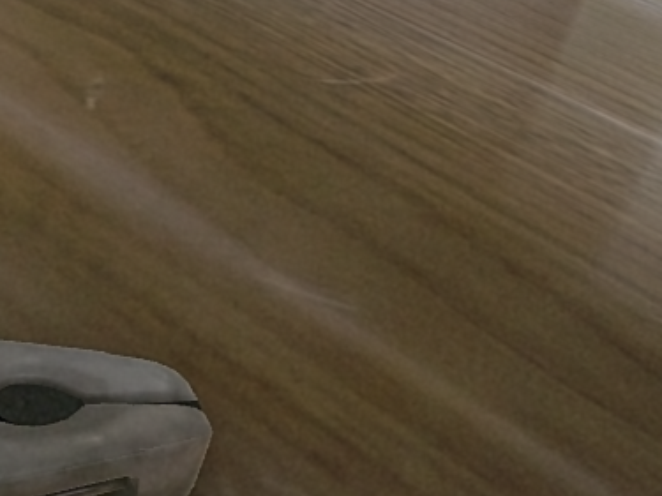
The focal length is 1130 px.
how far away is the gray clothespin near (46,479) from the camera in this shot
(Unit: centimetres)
From where the picture was taken, the gray clothespin near (46,479) is about 10.5 cm away.
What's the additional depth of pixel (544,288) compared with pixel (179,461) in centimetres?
Subtracting the depth of pixel (179,461) from that of pixel (544,288) gives 6.5 cm.
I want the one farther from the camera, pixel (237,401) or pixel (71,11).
In terms of distance to the camera, between pixel (237,401) and pixel (71,11) the larger belongs to pixel (71,11).
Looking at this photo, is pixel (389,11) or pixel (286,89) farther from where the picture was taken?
Of pixel (389,11) and pixel (286,89), the more distant from the viewpoint is pixel (389,11).
